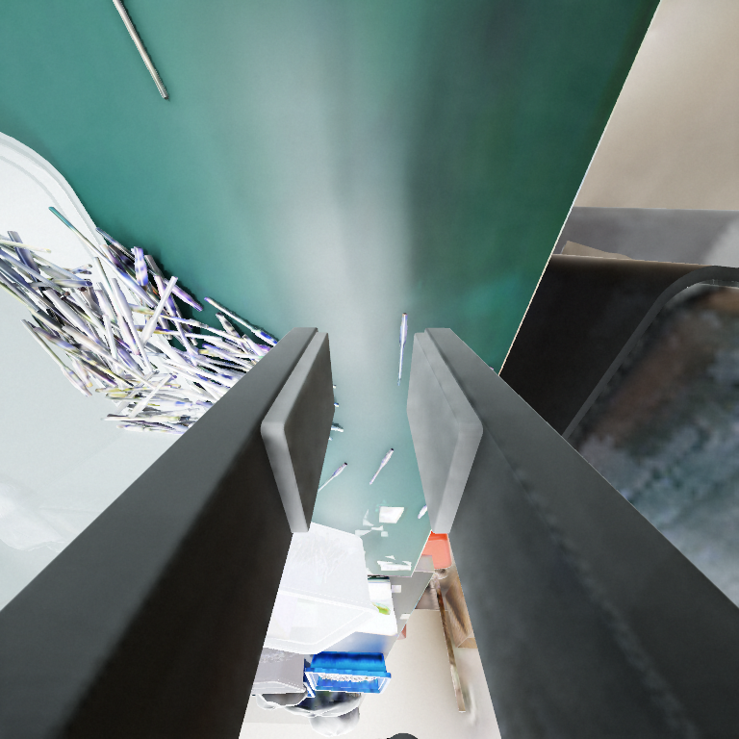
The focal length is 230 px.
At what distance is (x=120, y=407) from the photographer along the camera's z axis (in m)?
0.15

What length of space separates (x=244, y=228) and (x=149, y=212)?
0.05 meters

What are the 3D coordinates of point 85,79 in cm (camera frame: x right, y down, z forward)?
(-11.4, -11.7, 9.2)

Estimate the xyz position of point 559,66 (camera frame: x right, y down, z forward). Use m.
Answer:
(0.074, -0.118, 0.089)

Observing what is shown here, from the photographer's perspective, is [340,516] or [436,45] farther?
[340,516]

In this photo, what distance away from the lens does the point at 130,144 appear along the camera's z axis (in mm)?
101

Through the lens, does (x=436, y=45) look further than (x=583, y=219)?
No

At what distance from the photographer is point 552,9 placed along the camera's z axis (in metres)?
0.08

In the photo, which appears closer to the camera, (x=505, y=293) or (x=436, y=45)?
(x=436, y=45)

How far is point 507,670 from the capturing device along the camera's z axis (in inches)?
0.95

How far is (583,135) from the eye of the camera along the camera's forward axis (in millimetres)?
98

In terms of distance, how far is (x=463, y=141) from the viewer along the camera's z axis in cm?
10.0

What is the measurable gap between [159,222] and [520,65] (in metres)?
0.17

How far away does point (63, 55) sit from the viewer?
3.48 inches

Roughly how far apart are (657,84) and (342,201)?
3.752ft

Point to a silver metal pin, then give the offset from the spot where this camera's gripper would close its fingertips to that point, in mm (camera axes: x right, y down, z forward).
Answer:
(143,52), offset (-86, -122, 19)

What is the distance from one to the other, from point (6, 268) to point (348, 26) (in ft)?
0.60

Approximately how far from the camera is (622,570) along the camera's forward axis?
16 mm
